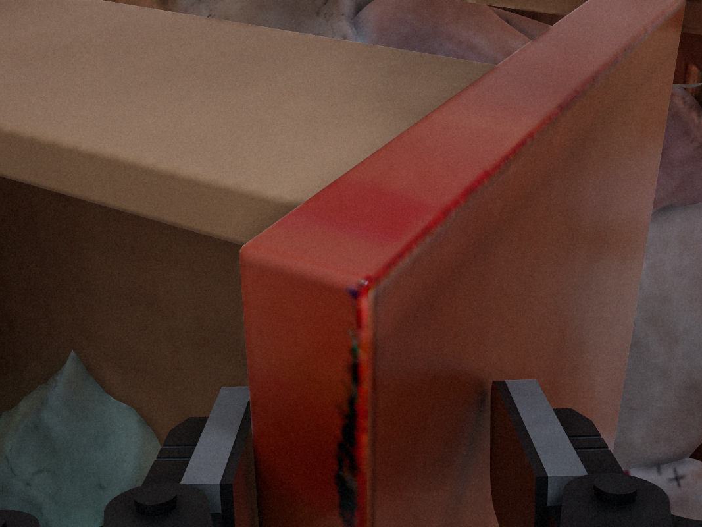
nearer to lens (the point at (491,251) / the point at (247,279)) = point at (247,279)
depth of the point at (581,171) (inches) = 6.9
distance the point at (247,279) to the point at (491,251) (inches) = 1.6
